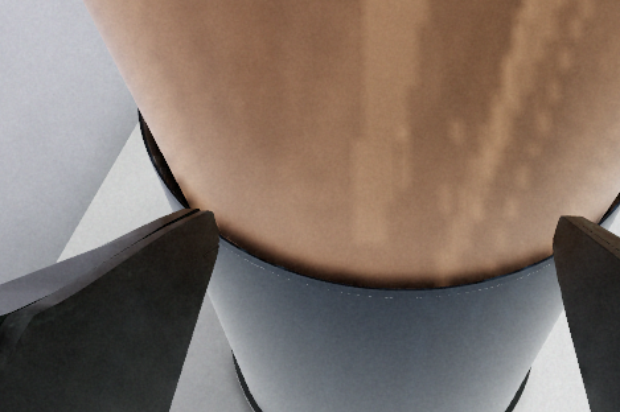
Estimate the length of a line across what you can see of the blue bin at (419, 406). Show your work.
Physical size ≈ 16.3 cm
Edge pixels: (232, 353), (529, 371)
Size in pixels = sqrt((529 - 232)^2 + (371 - 353)^2) = 298 px
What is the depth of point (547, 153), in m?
0.14
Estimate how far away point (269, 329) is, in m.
0.25
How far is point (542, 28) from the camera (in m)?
0.11
